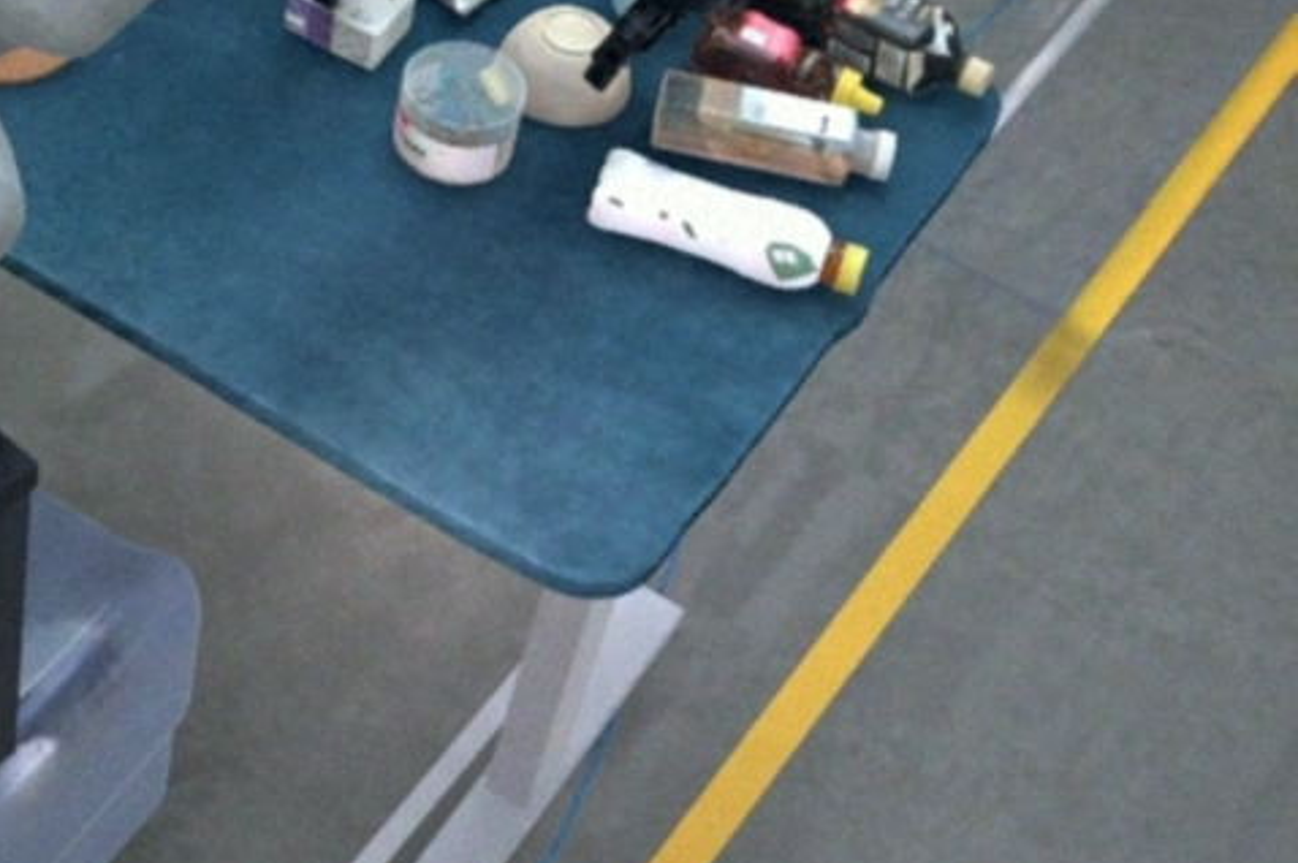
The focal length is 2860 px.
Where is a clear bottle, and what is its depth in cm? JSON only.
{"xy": [767, 118], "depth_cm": 234.5}
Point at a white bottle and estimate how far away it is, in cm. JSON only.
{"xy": [685, 202], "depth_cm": 226.3}
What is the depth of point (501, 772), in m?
2.88
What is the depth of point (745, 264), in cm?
226.7
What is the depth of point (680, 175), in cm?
228.1
